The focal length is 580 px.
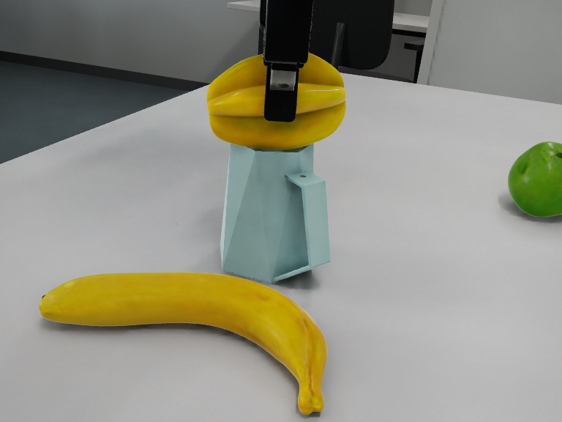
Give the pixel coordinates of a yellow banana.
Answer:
[135,297]

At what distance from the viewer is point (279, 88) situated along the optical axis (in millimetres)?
393

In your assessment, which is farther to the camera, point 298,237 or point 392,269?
point 392,269

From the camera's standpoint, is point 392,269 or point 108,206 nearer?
point 392,269

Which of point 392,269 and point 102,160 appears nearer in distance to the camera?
point 392,269

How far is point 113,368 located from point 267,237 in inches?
5.84

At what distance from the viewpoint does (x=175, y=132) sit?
0.815m

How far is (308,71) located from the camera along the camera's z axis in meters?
0.429

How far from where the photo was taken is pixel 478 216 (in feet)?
2.018

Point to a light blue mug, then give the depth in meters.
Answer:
(287, 215), 0.445 meters

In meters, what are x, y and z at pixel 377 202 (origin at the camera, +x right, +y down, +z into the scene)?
(0.107, -0.009, 0.631)

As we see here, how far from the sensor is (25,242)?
1.626 feet

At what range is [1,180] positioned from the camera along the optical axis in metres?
0.614

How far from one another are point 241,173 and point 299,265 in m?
0.091

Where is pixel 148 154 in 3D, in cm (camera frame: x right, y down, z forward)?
(-16.3, -6.9, 72.0)

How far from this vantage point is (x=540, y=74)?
1.645 meters

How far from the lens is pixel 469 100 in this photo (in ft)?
3.842

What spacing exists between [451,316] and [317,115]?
18.4 cm

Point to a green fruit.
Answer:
[551, 178]

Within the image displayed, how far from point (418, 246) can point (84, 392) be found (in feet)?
1.056
